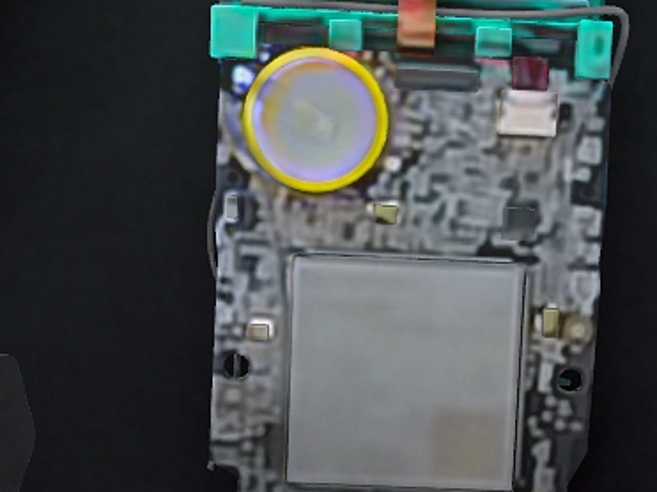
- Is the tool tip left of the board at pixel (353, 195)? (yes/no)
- no
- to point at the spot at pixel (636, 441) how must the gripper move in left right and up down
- right by 34 mm and down by 61 mm
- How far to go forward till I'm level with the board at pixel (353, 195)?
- 58 mm
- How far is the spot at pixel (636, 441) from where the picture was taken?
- 189 mm
